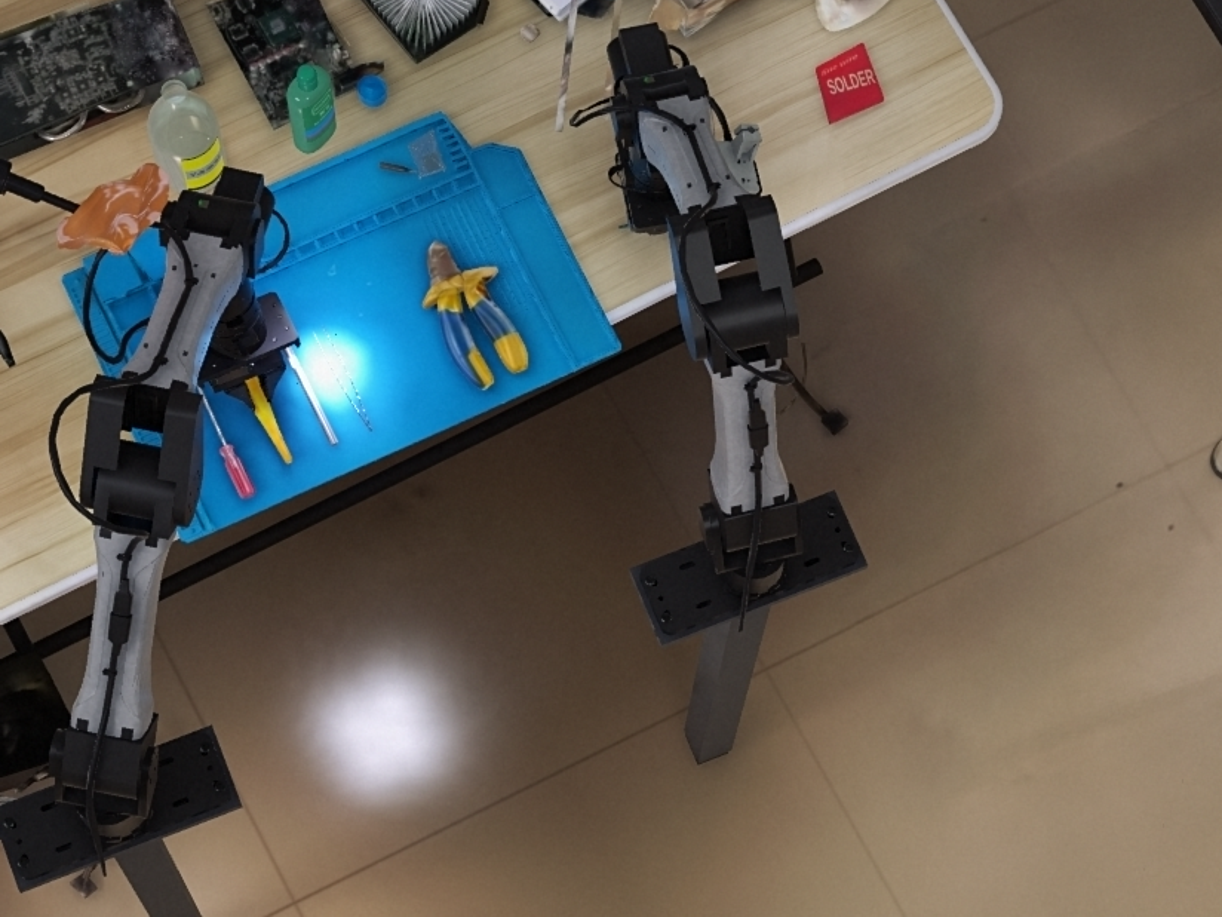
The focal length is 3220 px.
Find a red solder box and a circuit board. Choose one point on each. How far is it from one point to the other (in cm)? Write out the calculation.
Red solder box: pixel (850, 94), depth ≈ 319.5 cm
Circuit board: pixel (251, 30), depth ≈ 317.2 cm
Offset across the image ≈ 59.3 cm
Depth offset = 319.5 - 317.2 = 2.3 cm
Straight-line distance = √(offset across the image² + depth offset²) = √(59.3² + 2.3²) = 59.3 cm
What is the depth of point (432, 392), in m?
3.069
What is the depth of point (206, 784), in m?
2.915
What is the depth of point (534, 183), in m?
3.142
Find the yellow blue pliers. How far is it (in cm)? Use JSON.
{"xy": [494, 322], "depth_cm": 307.7}
